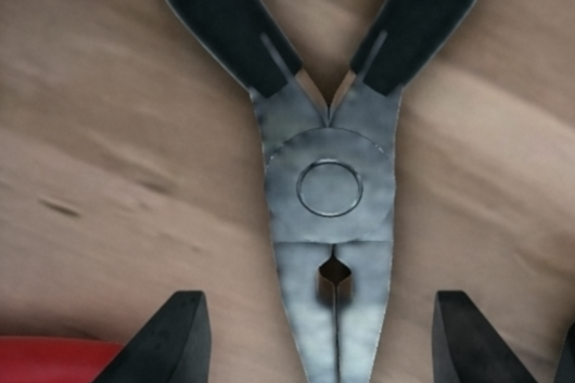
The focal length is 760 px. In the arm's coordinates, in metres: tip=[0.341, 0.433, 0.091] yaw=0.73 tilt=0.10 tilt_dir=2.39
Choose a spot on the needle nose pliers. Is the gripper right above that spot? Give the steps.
Needle nose pliers: pixel (345, 169)
Spot straight below the gripper: (326, 227)
Error right in the picture ≈ 0.002 m
Error up in the picture ≈ 0.010 m
Picture right, in the arm's axes = (cos(yaw), sin(yaw)) = (cos(0.73), sin(0.73)) = (0.745, 0.667)
Picture up, in the arm's axes = (-sin(yaw), cos(yaw)) = (-0.667, 0.745)
Move = error right * picture right + error up * picture up = 0.002 * (0.745, 0.667) + 0.010 * (-0.667, 0.745) = (-0.005, 0.009) m
Target = tip + move = (0.341, 0.433) + (-0.005, 0.009) = (0.336, 0.442) m
Distance to move = sqrt((-0.005)^2 + 0.009^2) = 0.010 m
Lined up (within 0.02 m)? 0.010 < 0.02, so yes
